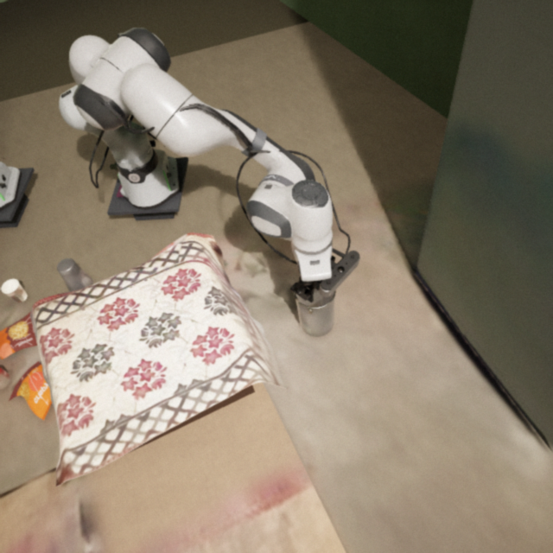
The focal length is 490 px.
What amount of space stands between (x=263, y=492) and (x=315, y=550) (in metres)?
0.161

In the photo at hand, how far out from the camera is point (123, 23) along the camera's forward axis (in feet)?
8.028

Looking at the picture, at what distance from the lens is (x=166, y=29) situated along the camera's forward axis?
93.13 inches

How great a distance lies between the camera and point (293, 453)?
1.132 meters

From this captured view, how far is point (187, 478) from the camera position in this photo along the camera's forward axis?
44.17 inches

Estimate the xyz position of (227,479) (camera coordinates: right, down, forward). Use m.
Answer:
(-0.111, 0.462, 1.110)

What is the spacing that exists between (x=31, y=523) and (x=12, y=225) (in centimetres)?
98.7

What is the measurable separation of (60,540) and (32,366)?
45.9 cm

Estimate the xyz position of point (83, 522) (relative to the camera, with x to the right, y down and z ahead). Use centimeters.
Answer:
(-43.0, 54.7, 109.0)

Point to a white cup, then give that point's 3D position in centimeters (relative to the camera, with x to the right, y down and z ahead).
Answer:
(14,288), at (-79.1, 3.5, 147.7)

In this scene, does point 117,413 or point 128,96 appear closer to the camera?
point 128,96

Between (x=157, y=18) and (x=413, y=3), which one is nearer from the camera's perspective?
(x=413, y=3)

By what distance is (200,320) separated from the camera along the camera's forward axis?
1199mm

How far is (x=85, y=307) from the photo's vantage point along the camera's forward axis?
126.0 centimetres

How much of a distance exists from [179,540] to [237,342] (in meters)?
0.438

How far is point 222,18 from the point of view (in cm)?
237.2

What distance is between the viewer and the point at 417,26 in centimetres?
167.8
